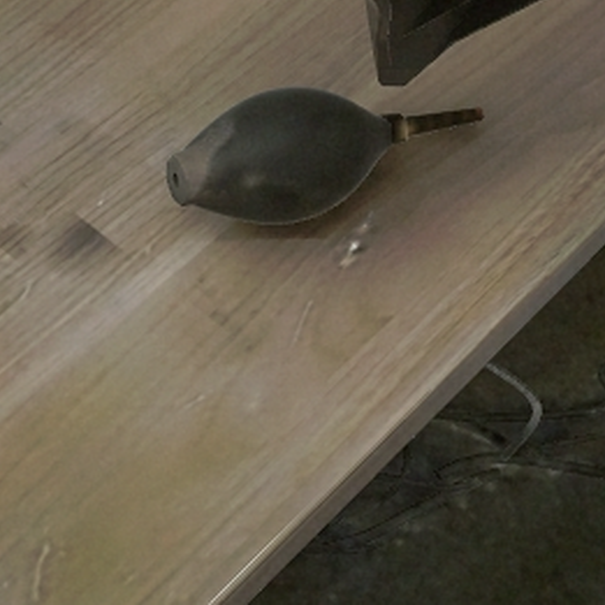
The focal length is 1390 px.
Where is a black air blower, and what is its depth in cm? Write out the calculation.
Position in the image: (311, 130)
Edges: (287, 86), (350, 192)
Apparent size = sqrt((350 - 287)**2 + (192 - 86)**2) = 123 px
True size ~ 4.8 cm
Distance from the camera = focal length * true size / apparent size = 1390 * 4.8 / 123 = 54.2 cm
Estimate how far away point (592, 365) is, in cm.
151.8
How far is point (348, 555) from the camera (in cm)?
140.0
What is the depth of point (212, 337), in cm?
53.1
